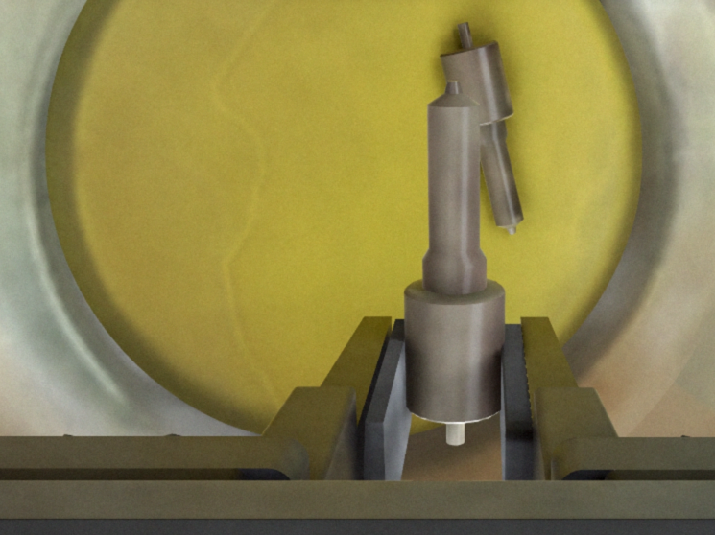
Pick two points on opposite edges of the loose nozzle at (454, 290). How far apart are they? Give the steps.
Actual size ≈ 5.0 cm
Edge pixels: (454, 80), (454, 444)
Size in pixels = 444 - 80 = 364 px
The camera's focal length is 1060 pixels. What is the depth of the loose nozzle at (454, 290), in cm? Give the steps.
Distance from the camera = focal length · actual size / size in pixels = 1060 · 5.0 / 364 = 14.6 cm
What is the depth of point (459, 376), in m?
0.140
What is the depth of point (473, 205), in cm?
13.9
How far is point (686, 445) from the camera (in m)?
0.081
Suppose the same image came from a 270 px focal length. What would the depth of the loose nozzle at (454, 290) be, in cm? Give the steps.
Distance from the camera = focal length · actual size / size in pixels = 270 · 5.0 / 364 = 3.7 cm
